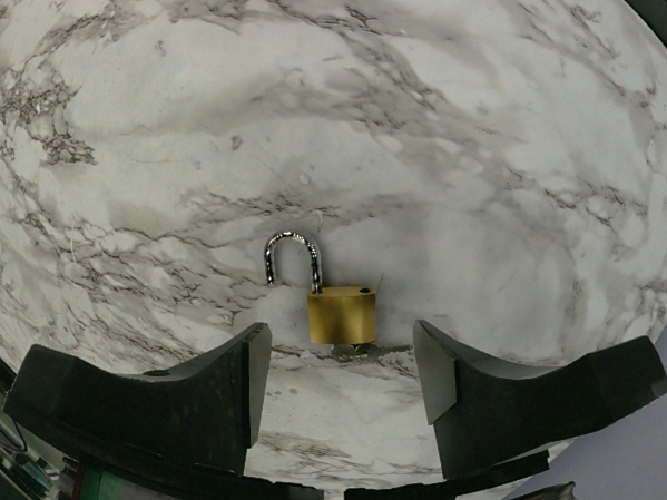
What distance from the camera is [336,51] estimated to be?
0.12 meters

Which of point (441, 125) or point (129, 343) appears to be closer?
point (441, 125)

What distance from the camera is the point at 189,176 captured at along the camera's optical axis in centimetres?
14.7

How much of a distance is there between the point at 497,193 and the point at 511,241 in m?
0.03

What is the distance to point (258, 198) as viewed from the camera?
0.15 m

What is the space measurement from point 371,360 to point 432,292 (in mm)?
57

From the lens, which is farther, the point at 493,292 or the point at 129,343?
the point at 129,343

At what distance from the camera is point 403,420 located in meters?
0.20

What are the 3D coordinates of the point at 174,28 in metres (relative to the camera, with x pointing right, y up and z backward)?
(-0.090, 0.126, -0.118)

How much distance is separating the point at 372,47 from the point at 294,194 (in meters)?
0.09

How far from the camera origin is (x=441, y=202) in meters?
0.15

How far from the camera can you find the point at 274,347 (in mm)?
182

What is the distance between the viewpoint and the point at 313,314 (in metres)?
0.16

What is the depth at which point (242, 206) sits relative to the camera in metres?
0.15

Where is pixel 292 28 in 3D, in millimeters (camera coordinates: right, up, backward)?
(-21, 113, -120)

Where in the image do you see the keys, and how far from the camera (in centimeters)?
(378,350), 17.6 centimeters

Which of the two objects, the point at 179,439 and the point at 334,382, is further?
the point at 334,382

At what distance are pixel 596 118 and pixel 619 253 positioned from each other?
106 mm

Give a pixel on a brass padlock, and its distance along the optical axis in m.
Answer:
(345, 309), 0.155 m
